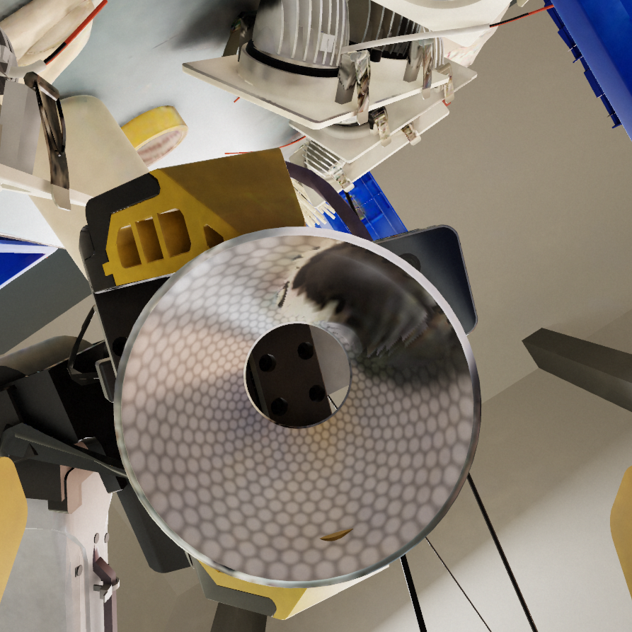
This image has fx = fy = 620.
Would you say pixel [333, 110] is behind the silver reflector @ [275, 514], depth-wise, from the camera's view? Reply YES or NO.
Answer:
YES
What depth does the camera see the white light fixture @ [344, 64] at in cm?
Answer:
52.7 cm
Tell me how far into the scene pixel [95, 598] sits, measured from the camera. Measure in cm.
Answer:
32.8 cm
How much distance separates the camera from pixel [8, 132] in cm?
Answer:
27.2 cm
